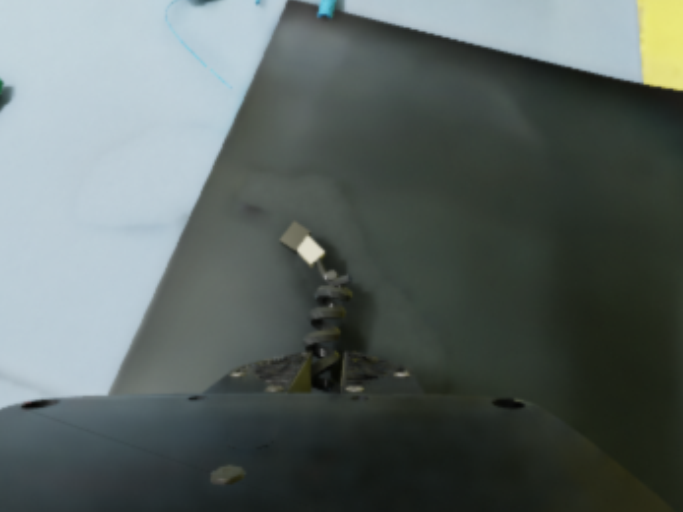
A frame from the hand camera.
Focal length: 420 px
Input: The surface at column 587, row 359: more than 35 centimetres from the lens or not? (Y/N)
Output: N
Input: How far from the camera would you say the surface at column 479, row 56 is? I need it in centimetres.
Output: 25.2 centimetres
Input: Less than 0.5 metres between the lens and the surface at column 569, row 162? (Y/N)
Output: Y
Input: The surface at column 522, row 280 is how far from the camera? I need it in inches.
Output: 8.5 inches
